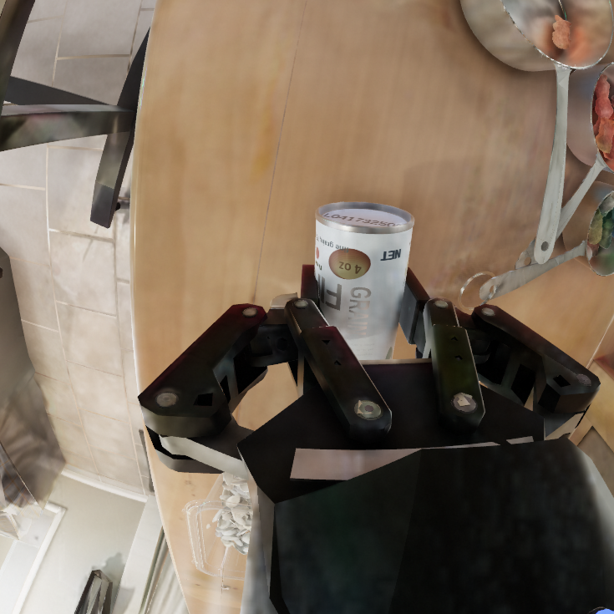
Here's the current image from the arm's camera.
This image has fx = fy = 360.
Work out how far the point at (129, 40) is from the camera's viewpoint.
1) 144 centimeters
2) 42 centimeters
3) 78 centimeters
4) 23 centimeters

3

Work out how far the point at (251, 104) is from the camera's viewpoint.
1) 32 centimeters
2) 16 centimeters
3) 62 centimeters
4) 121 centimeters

2

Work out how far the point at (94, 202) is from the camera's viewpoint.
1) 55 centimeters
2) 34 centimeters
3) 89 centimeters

3

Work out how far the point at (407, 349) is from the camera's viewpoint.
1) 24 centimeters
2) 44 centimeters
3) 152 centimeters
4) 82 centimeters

1

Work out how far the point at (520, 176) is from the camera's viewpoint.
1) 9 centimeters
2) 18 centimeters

2

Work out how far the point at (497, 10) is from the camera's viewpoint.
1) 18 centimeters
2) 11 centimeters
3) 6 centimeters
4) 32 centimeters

2

